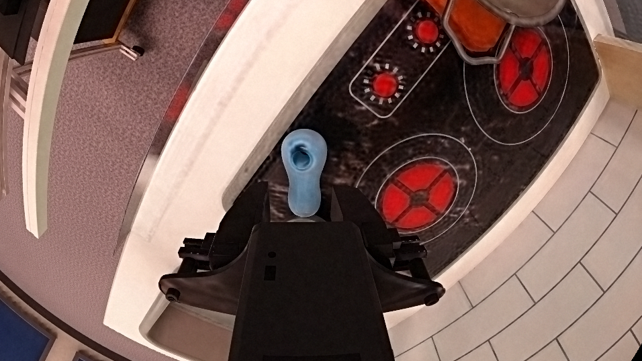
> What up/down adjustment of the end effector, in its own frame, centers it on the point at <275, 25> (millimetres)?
You'd move 86 mm up.
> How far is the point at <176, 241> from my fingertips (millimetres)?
About 112 mm straight-line.
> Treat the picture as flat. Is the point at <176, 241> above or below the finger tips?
The point at <176, 241> appears below the finger tips in the picture.
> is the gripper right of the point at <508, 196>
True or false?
False
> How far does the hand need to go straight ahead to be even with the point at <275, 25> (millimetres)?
21 mm more.
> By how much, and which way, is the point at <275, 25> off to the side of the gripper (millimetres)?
Roughly 13 mm left.
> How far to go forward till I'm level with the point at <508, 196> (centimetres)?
Estimated 2 cm.
